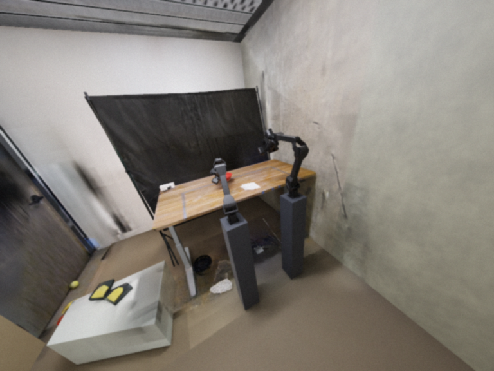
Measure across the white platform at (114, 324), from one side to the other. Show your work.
Actual span ~ 56.0 cm
Opposite edges: (100, 283), (125, 354)
Apparent span = sqrt((125 - 100)**2 + (354 - 283)**2) = 75 px
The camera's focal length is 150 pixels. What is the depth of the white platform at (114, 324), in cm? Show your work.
Distance from the camera = focal length * actual span / apparent span = 150 * 56.0 / 75 = 112.0 cm
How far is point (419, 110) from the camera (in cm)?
76.3
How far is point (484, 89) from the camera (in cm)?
59.5
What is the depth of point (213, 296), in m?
1.35
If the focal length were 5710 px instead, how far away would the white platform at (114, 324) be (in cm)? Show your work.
Distance from the camera = focal length * actual span / apparent span = 5710 * 56.0 / 75 = 4263.5 cm
